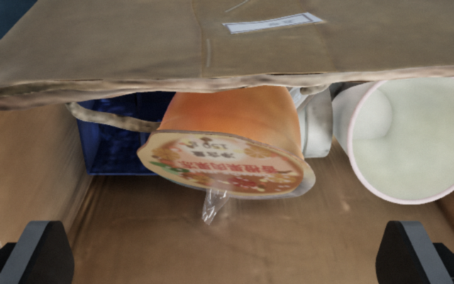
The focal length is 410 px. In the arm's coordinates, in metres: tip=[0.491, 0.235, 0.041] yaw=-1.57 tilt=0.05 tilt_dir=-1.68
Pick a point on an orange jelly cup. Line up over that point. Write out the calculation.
Orange jelly cup: at (228, 152)
Where the gripper would land: (216, 97)
Error right in the picture ≈ 0.005 m
Error up in the picture ≈ -0.023 m
Picture right, in the arm's axes = (cos(yaw), sin(yaw)) = (cos(-1.57), sin(-1.57)) = (0.001, -1.000)
Picture up, in the arm's axes = (-sin(yaw), cos(yaw)) = (1.000, 0.001)
Move = error right × picture right + error up × picture up = 0.005 × (0.001, -1.000) + (-0.023) × (1.000, 0.001) = (-0.023, -0.005) m
Goal = tip + move = (0.491, 0.235) + (-0.023, -0.005) = (0.468, 0.230) m
Distance to move = √((-0.023)² + (-0.005)²) = 0.024 m
Already lined up (within 0.02 m)? 0.024 ≥ 0.02, so no
